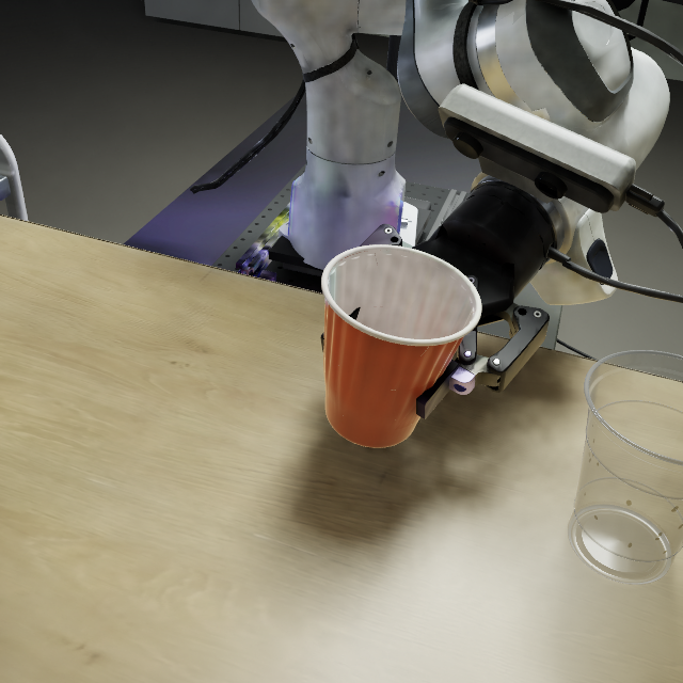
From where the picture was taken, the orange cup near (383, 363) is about 18 in away.
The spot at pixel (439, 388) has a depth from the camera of 20 in.
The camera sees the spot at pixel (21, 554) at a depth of 19 in.
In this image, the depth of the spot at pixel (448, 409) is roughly 24 in.
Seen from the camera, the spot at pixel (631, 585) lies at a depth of 19 in.
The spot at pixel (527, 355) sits 21 in from the camera.
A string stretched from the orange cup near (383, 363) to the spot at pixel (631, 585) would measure 8 in.
